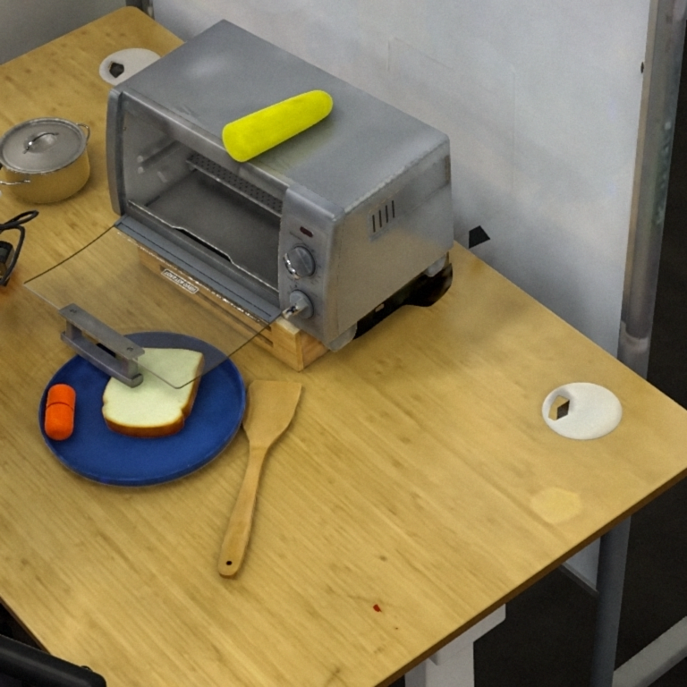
lens-to-grey toaster oven seen at (343, 211) distance: 7.2 feet
the wooden spatula seen at (276, 417) depth: 7.5 feet
depth order the pot seen at (25, 189) vs the yellow rounded block seen at (246, 135) - farther: the pot
farther from viewpoint point (646, 539) vs point (319, 24): point (646, 539)
distance from camera to point (366, 485): 7.3 feet
point (14, 121) camera depth: 9.0 feet
point (233, 662) z distance from camera: 6.7 feet
